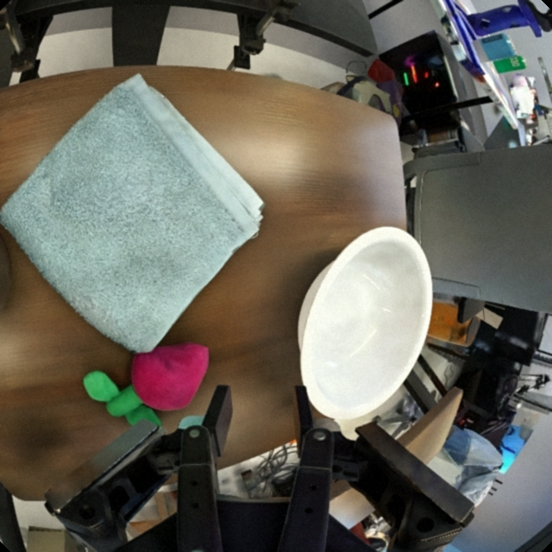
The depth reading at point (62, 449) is 0.17 m.
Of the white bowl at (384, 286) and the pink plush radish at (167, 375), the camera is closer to the pink plush radish.
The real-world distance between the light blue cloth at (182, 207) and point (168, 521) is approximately 0.19 m.
